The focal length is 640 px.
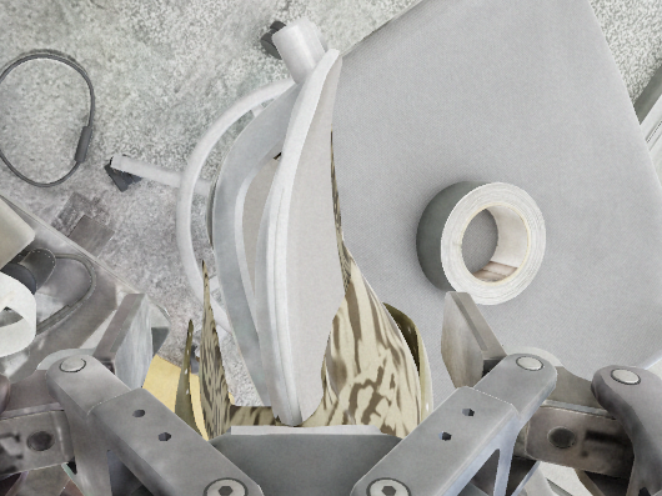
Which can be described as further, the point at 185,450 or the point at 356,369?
the point at 356,369

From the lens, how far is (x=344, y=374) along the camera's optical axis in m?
0.224

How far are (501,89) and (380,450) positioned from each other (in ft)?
2.037

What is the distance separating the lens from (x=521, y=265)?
0.657 m

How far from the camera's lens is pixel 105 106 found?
1261 mm

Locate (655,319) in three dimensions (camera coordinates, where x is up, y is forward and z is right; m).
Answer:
(-0.084, 0.779, 0.379)

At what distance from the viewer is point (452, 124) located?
66.3 cm

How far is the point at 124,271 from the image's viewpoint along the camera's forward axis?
51.29 inches

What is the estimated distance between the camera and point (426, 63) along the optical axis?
643 mm

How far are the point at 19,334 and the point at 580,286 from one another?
59.2 cm

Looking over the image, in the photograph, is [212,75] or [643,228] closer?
[643,228]

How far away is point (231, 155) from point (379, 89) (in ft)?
0.745

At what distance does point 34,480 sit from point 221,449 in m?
0.462

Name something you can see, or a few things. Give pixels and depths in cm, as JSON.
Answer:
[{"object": "tape", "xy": [445, 230], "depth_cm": 62.1}]

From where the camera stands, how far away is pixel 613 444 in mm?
138

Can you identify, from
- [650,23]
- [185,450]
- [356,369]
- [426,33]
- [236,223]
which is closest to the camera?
[185,450]

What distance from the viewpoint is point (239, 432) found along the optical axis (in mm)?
123

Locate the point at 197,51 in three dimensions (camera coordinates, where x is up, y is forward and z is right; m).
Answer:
(0.404, 1.311, -0.275)
